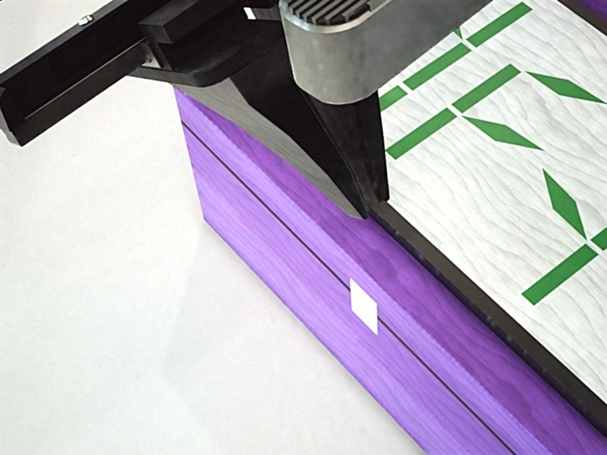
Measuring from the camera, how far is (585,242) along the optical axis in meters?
0.39

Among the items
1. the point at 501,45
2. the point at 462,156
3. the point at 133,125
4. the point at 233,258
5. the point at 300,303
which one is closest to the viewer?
the point at 462,156

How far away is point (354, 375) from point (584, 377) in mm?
130

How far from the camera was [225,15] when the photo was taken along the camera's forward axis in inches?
12.87

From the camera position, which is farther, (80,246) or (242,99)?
(80,246)

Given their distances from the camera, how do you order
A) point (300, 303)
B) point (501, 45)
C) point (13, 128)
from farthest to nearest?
point (300, 303), point (501, 45), point (13, 128)

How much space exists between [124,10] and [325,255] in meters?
0.13

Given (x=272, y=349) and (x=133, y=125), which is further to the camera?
(x=133, y=125)

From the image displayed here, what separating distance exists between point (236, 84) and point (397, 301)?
0.11 m

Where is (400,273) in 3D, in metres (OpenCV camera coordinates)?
(0.033, 0.015, 0.394)

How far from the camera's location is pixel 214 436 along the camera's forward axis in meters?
0.47

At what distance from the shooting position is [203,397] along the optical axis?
18.73 inches

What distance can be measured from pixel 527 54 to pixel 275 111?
0.456ft

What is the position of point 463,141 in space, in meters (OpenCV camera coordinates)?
(0.057, -0.030, 0.417)

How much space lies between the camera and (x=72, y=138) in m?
0.56

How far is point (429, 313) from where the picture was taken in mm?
385

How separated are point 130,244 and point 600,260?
22.1 centimetres

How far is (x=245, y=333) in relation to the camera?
491mm

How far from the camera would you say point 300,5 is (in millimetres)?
252

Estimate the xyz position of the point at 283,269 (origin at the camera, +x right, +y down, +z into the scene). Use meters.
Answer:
(-0.008, 0.017, 0.471)

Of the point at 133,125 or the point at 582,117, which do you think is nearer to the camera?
the point at 582,117

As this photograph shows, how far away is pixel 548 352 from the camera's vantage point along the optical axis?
14.45 inches

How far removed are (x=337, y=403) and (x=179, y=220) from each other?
0.381 feet
